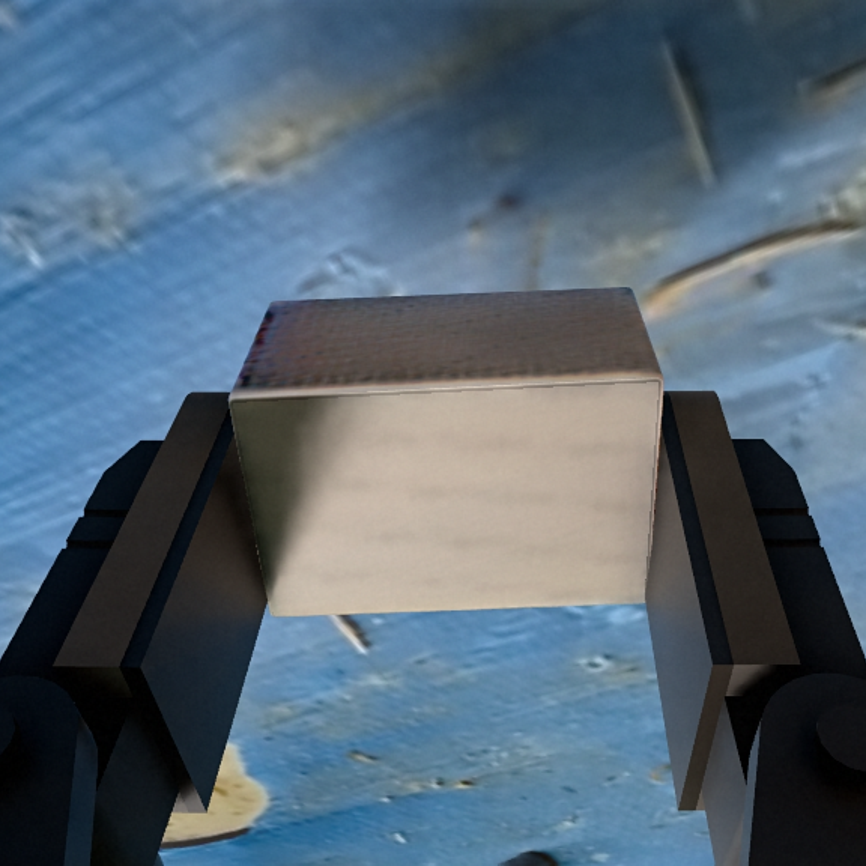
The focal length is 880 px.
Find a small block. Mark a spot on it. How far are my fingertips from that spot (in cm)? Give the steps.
Where the fingertips would meet: at (455, 484), depth ≈ 9.7 cm
Small block: at (376, 421), depth ≈ 8.3 cm
Ahead = object depth − fingertip depth = 8.3 − 9.7 = -1.4 cm
Right of the fingertips ≈ -0.7 cm
Down from the fingertips ≈ -0.7 cm
Total distance = √(ahead² + right² + down²) = √((-1.4)² + (-0.7)² + (-0.7)²) = 1.7 cm
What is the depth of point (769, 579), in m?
0.072
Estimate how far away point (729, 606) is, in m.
0.070
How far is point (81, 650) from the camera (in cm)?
6.6
